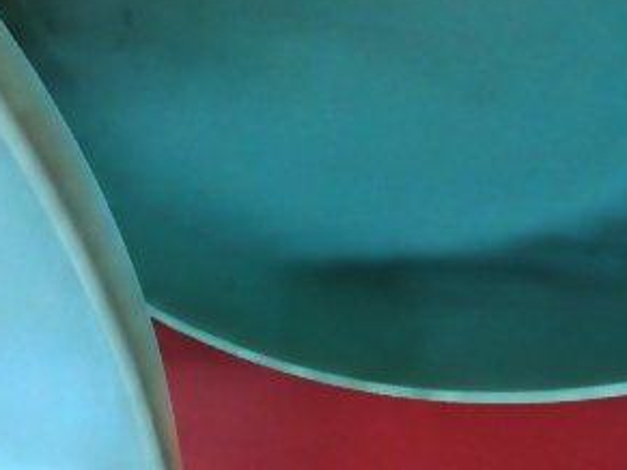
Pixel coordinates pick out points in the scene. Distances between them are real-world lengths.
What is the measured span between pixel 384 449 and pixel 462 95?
0.239 ft

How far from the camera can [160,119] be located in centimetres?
14.9

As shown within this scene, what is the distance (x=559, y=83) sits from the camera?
129mm

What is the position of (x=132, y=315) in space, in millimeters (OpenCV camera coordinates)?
(-15, 7, 74)

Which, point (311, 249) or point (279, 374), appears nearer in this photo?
point (311, 249)

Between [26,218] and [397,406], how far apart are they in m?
0.095

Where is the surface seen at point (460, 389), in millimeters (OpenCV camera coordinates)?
(20, 22, 129)

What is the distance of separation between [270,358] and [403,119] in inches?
1.61

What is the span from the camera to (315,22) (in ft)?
0.443

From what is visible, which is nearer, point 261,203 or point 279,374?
point 261,203

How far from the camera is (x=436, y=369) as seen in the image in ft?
0.435

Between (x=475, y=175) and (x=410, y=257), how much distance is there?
1.7 cm

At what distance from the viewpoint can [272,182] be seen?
14.7 centimetres

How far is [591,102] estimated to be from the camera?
5.05 inches

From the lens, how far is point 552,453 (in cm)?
16.4

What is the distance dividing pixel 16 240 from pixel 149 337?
2.3cm

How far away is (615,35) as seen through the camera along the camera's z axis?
0.124 metres

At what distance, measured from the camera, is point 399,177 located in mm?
140

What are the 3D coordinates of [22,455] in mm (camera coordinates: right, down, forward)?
(-35, 27, 105)

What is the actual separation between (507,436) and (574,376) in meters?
0.044
